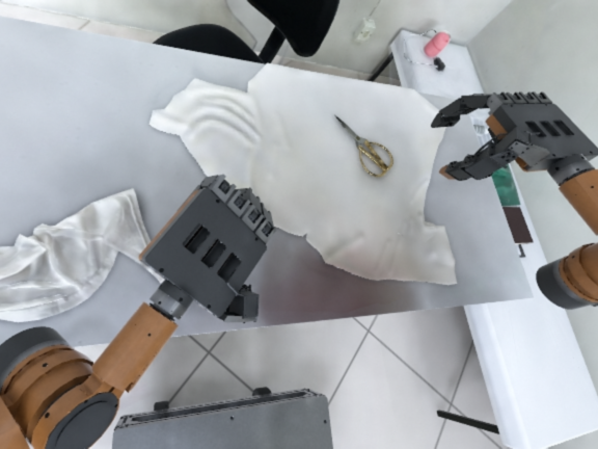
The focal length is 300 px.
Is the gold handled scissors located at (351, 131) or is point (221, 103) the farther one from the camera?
It would be the gold handled scissors located at (351, 131).
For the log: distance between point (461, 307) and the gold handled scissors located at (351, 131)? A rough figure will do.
About 135 centimetres.
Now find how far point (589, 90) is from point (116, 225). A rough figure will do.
It's about 175 centimetres.
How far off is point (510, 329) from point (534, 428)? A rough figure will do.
Best guess: 31 centimetres.
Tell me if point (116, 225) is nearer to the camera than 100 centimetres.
yes
